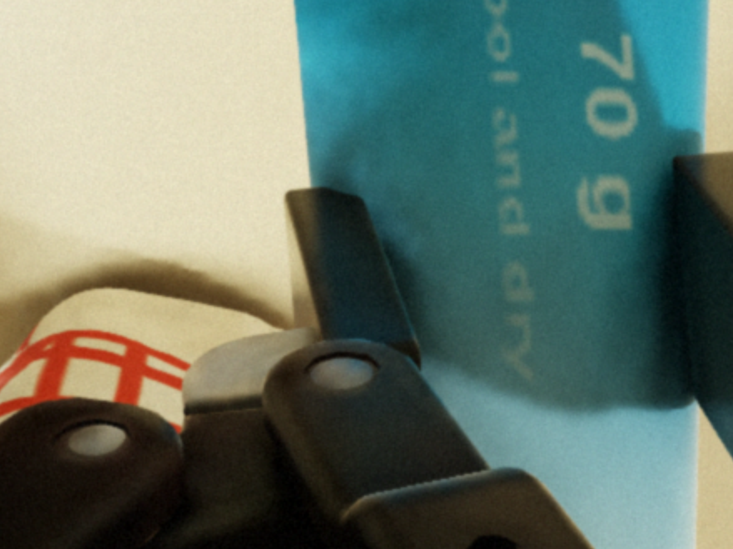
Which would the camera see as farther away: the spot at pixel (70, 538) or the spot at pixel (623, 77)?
spot at pixel (623, 77)

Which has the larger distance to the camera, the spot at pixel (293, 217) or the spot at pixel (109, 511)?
spot at pixel (293, 217)

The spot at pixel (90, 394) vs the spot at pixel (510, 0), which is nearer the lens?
spot at pixel (510, 0)

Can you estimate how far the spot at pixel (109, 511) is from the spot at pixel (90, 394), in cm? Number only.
27.9

